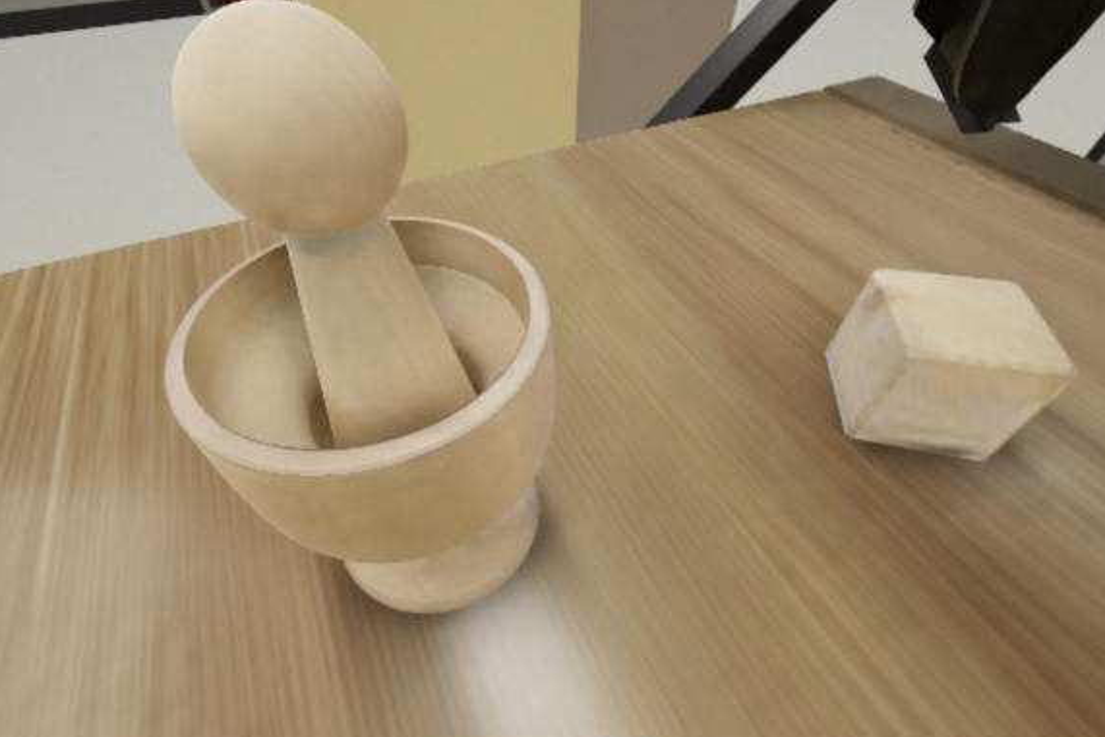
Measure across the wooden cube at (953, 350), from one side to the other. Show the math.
Physical size ≈ 4.0 cm
Opposite edges: (934, 452), (967, 276)
Apparent size = √((967 - 934)² + (452 - 276)²) = 179 px
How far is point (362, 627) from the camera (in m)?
0.094
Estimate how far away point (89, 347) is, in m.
0.141
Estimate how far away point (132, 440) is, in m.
0.121
